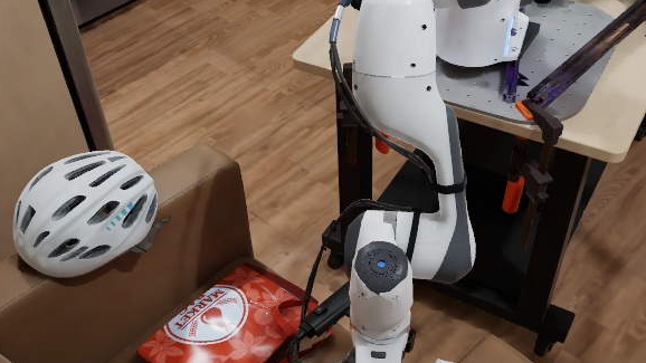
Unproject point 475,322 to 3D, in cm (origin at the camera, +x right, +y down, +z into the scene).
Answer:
(39.3, 36.6, 191.1)

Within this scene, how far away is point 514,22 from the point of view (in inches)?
57.45

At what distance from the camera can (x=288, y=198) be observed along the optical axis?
7.472ft

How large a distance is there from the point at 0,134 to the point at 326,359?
873mm

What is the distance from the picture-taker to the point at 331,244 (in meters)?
1.982

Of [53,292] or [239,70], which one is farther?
[239,70]

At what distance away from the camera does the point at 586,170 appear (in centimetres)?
144.8

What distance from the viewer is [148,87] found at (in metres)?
2.755

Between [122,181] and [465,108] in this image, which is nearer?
[122,181]

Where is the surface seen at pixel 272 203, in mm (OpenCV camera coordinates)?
(-160, 70, 2262)

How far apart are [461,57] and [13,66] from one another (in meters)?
0.922

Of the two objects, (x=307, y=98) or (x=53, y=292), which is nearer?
(x=53, y=292)

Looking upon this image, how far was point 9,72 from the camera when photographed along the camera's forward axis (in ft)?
4.951

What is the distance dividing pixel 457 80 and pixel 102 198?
709 millimetres

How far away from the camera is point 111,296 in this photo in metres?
1.279

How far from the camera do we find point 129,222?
1.170m

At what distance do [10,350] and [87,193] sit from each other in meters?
0.298
